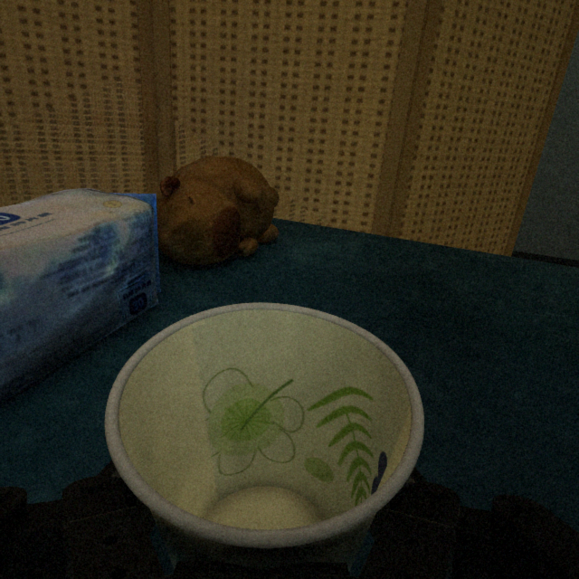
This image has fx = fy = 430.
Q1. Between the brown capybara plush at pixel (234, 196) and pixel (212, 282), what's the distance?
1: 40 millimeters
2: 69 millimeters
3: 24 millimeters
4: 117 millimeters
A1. 4: 117 millimeters

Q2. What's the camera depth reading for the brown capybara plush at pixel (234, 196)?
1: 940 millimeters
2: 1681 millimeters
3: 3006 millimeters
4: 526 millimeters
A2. 4: 526 millimeters

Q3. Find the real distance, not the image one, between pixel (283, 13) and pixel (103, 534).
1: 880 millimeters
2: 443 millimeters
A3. 1: 880 millimeters

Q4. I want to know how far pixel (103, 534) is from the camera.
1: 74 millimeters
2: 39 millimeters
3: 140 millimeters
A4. 1: 74 millimeters

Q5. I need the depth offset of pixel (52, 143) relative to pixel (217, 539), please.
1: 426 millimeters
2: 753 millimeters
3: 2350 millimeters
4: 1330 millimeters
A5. 2: 753 millimeters

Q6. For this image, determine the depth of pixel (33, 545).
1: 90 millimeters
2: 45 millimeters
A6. 1: 90 millimeters

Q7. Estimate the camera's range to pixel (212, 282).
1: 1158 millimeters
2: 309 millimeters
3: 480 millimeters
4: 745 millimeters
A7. 3: 480 millimeters

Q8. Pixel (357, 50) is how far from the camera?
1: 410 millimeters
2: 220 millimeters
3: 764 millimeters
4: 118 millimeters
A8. 3: 764 millimeters

